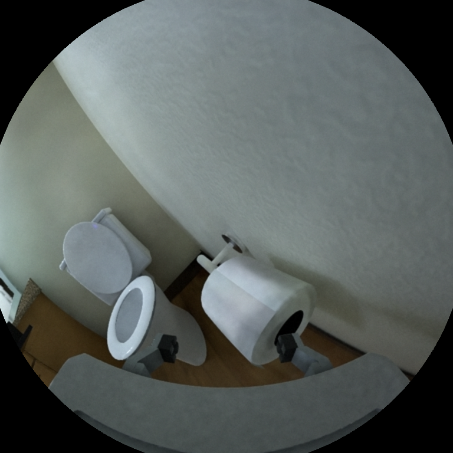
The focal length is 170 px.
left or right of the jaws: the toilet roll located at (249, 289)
Hmm, right.
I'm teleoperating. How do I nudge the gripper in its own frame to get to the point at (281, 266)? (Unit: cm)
8.0 centimetres right, 0.8 centimetres up and 13.0 centimetres forward, relative to the hand.
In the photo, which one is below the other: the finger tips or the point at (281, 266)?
The finger tips appear below the point at (281, 266) in the photo.
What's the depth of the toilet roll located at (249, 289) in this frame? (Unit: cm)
Roughly 15.1 centimetres.
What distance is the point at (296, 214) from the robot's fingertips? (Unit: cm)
The fingertips are 11.1 centimetres from the point at (296, 214).
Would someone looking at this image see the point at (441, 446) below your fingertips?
Yes.
